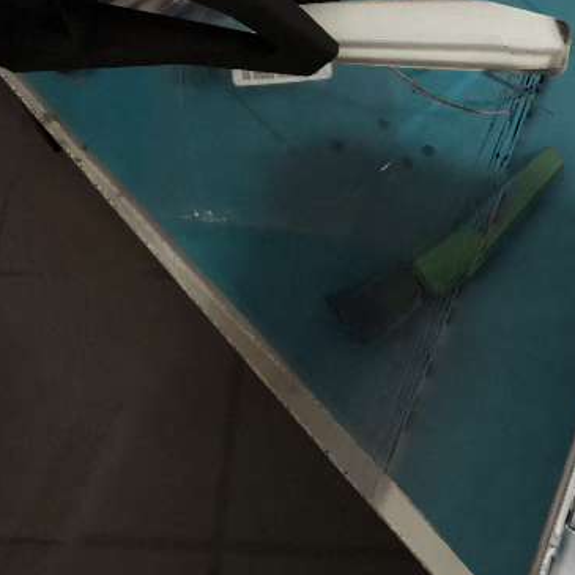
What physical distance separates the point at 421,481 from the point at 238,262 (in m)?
0.111

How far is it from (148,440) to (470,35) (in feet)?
3.740

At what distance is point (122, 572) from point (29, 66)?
110.6 centimetres

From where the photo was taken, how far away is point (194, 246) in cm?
46.5

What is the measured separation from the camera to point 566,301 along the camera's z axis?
432mm

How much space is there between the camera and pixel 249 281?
455mm

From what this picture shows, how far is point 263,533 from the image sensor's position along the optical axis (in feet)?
4.330

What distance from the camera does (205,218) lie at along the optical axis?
47.0 cm

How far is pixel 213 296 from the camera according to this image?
17.92 inches

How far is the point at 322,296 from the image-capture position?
44.8 centimetres

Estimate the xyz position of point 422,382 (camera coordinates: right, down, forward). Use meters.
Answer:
(0.049, 0.034, 0.428)

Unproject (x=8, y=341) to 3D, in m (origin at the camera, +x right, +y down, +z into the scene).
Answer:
(-0.336, 0.063, 1.467)

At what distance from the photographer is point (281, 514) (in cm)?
132.6
